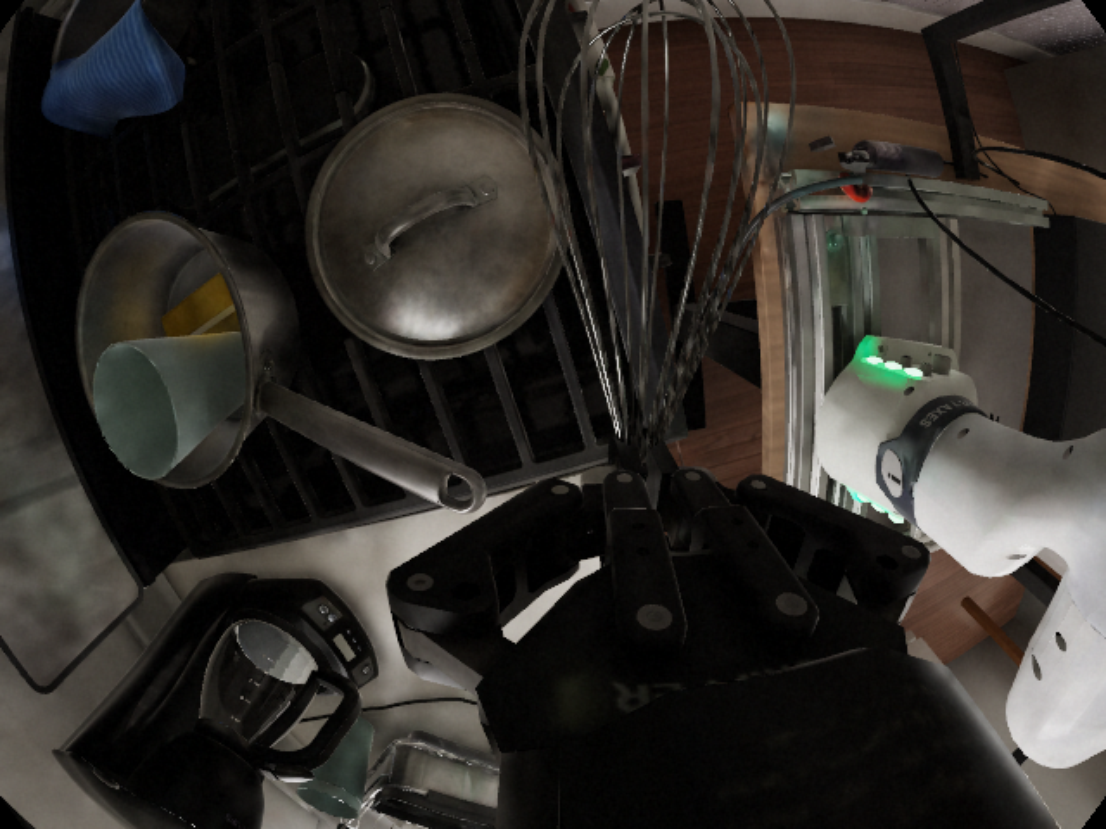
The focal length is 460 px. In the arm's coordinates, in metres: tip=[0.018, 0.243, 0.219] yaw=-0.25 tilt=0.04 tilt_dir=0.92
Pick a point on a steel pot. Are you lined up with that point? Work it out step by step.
Steel pot: at (137, 284)
Going straight down, the gripper lands at: (583, 348)
Gap right in the picture ~ -0.364 m
Gap up in the picture ~ 0.084 m
Picture right, in the arm's axes = (cos(yaw), sin(yaw)) = (cos(-0.25), sin(-0.25)) = (0.969, -0.247)
Picture up, in the arm's axes = (-sin(yaw), cos(yaw)) = (0.247, 0.969)
Move = gap right * picture right + gap up * picture up = -0.364 * (0.969, -0.247) + 0.084 * (0.247, 0.969) = (-0.332, 0.171) m
Target = tip + move = (0.018, 0.243) + (-0.332, 0.171) = (-0.314, 0.414) m
Distance to move = sqrt((-0.332)**2 + 0.171**2) = 0.373 m
Lined up (within 0.02 m)? 0.373 >= 0.02, so no
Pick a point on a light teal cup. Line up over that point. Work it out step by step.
Light teal cup: at (194, 391)
Going straight down, the gripper lands at: (583, 348)
Gap right in the picture ~ -0.245 m
Gap up in the picture ~ 0.010 m, ignoring height (the point only appears below the landing spot because of the viewpoint)
Picture right, in the arm's axes = (cos(yaw), sin(yaw)) = (cos(-0.25), sin(-0.25)) = (0.969, -0.247)
Picture up, in the arm's axes = (-sin(yaw), cos(yaw)) = (0.247, 0.969)
Move = gap right * picture right + gap up * picture up = -0.245 * (0.969, -0.247) + 0.010 * (0.247, 0.969) = (-0.235, 0.070) m
Target = tip + move = (0.018, 0.243) + (-0.235, 0.070) = (-0.217, 0.313) m
Distance to move = sqrt((-0.235)**2 + 0.070**2) = 0.245 m
Lined up before moving (within 0.02 m)? 0.245 >= 0.02, so no
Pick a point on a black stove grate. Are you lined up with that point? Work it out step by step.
Black stove grate: at (305, 487)
Going straight down, the gripper lands at: (583, 348)
Gap right in the picture ~ -0.244 m
Gap up in the picture ~ -0.110 m
Picture right, in the arm's axes = (cos(yaw), sin(yaw)) = (cos(-0.25), sin(-0.25)) = (0.969, -0.247)
Picture up, in the arm's axes = (-sin(yaw), cos(yaw)) = (0.247, 0.969)
Move = gap right * picture right + gap up * picture up = -0.244 * (0.969, -0.247) + (-0.110) * (0.247, 0.969) = (-0.264, -0.046) m
Target = tip + move = (0.018, 0.243) + (-0.264, -0.046) = (-0.246, 0.197) m
Distance to move = sqrt((-0.264)**2 + (-0.046)**2) = 0.268 m
Lined up (within 0.02 m)? 0.268 >= 0.02, so no
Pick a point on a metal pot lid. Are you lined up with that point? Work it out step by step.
Metal pot lid: at (443, 199)
Going straight down, the gripper lands at: (583, 348)
Gap right in the picture ~ -0.093 m
Gap up in the picture ~ 0.109 m
Picture right, in the arm's axes = (cos(yaw), sin(yaw)) = (cos(-0.25), sin(-0.25)) = (0.969, -0.247)
Picture up, in the arm's axes = (-sin(yaw), cos(yaw)) = (0.247, 0.969)
Move = gap right * picture right + gap up * picture up = -0.093 * (0.969, -0.247) + 0.109 * (0.247, 0.969) = (-0.063, 0.129) m
Target = tip + move = (0.018, 0.243) + (-0.063, 0.129) = (-0.045, 0.372) m
Distance to move = sqrt((-0.063)**2 + 0.129**2) = 0.144 m
Lined up (within 0.02 m)? 0.144 >= 0.02, so no
